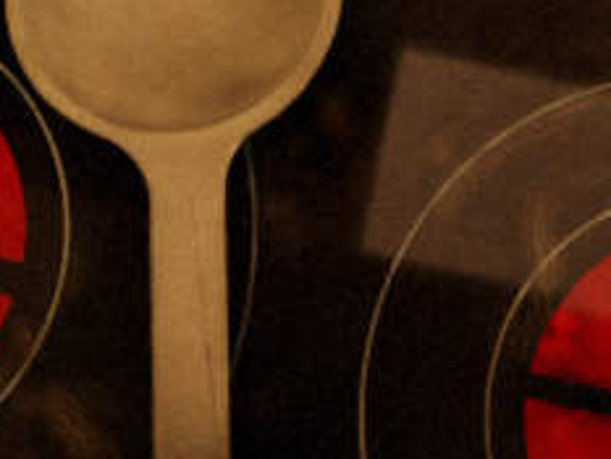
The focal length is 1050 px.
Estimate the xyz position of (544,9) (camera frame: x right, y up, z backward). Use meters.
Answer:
(0.031, 0.029, -0.137)

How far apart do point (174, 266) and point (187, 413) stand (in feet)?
0.06

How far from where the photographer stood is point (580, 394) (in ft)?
0.42

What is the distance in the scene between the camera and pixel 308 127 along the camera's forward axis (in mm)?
132

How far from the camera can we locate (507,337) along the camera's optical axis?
0.13m

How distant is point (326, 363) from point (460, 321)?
17mm

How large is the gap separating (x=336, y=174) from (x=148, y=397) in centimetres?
3.6

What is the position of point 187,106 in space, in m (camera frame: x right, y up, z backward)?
(-0.014, 0.015, -0.126)

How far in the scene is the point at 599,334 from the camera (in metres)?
0.13

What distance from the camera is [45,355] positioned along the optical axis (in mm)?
125

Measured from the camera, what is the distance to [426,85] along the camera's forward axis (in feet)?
0.44

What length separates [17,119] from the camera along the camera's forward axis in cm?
13.1

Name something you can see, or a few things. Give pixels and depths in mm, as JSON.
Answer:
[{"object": "grey ladle spoon", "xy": [218, 11], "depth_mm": 130}]

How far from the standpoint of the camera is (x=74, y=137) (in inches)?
5.14
